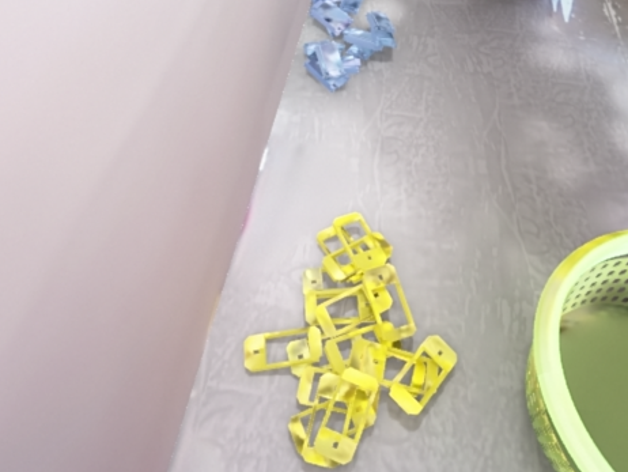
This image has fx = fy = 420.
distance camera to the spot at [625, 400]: 31.1 centimeters
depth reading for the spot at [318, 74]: 50.2 centimeters
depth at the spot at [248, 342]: 34.0 centimeters
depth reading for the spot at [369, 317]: 33.7 centimeters
